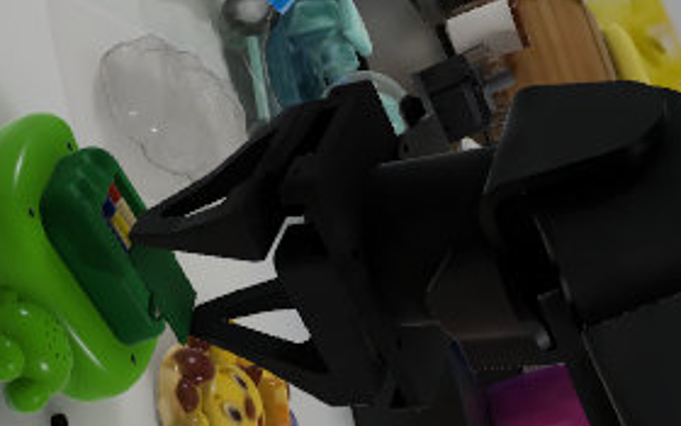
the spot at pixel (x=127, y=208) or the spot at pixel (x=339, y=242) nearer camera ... The spot at pixel (x=339, y=242).
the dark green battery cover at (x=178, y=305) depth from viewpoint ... 45.5 cm.
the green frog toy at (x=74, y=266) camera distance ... 46.7 cm.
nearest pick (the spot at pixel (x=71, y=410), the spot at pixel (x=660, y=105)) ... The spot at pixel (x=660, y=105).
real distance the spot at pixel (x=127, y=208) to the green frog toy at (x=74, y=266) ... 4.5 cm.
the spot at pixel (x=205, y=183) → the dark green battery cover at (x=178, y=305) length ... 5.6 cm.
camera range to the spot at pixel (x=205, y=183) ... 42.8 cm.
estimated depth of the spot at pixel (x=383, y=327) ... 38.7 cm.
